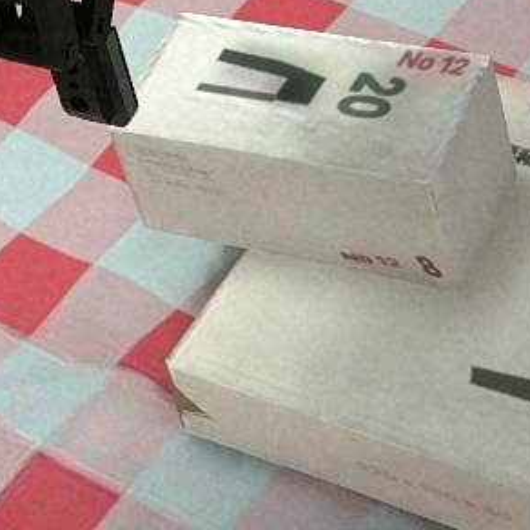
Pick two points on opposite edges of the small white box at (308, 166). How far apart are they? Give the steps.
Actual size ~ 7.9 cm
Opposite edges: (290, 257), (335, 34)
Size in the image = sqrt((335 - 290)**2 + (257 - 34)**2) = 227 px
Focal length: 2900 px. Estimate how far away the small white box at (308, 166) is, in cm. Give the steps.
Depth = focal length * actual size / size in the image = 2900 * 7.9 / 227 = 100.9 cm
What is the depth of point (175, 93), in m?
1.01
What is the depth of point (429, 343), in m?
0.98
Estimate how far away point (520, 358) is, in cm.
96.4
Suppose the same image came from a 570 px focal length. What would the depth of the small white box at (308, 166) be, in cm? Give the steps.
Depth = focal length * actual size / size in the image = 570 * 7.9 / 227 = 19.8 cm
